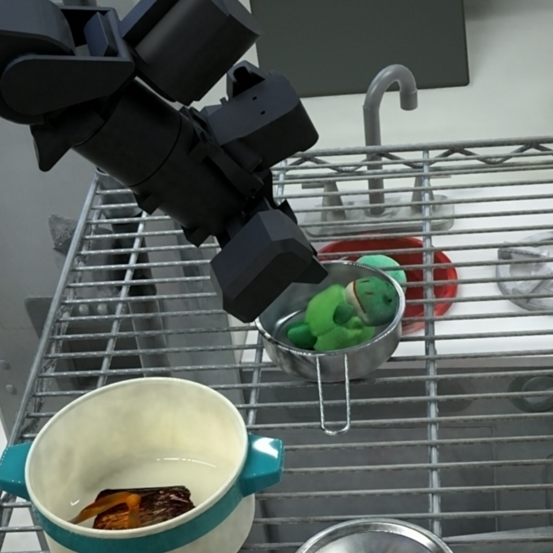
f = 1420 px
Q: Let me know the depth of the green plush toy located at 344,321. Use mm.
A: approximately 899 millimeters
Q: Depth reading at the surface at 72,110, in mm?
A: approximately 836 millimeters
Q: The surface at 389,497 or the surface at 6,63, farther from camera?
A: the surface at 389,497
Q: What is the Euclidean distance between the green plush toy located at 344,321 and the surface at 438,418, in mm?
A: approximately 86 millimeters
